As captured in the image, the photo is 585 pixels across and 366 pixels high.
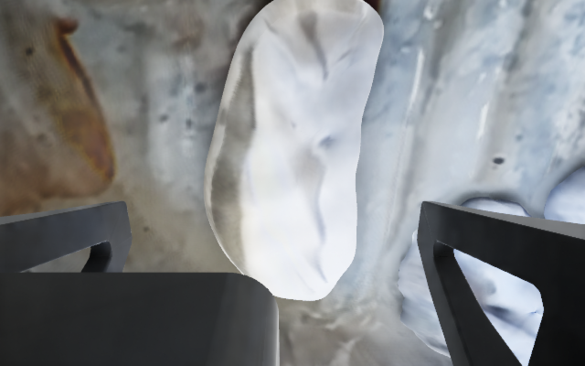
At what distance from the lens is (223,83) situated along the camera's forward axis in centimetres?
16.1

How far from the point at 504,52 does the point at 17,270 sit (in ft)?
0.534

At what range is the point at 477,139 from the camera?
0.168 m

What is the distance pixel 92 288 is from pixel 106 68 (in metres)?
0.136

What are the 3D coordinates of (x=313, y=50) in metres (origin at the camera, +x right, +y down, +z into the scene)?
(0.007, -0.042, 0.136)

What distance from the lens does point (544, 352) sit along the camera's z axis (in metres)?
0.071

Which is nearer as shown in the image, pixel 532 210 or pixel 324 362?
pixel 532 210

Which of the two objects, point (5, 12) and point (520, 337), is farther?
point (520, 337)

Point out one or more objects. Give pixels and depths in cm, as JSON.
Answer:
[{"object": "white sock", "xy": [291, 52], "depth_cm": 13.6}]

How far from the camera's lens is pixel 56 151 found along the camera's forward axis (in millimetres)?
174

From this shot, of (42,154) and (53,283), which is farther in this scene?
(42,154)

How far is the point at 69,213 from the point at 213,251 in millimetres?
100

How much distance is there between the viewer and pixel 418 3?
0.150 meters

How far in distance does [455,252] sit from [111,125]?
151mm

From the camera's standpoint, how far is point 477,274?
0.586ft

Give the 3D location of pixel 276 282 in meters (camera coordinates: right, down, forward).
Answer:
(-0.006, 0.040, 0.171)

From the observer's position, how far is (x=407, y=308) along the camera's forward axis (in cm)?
19.2

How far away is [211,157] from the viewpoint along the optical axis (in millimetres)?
163
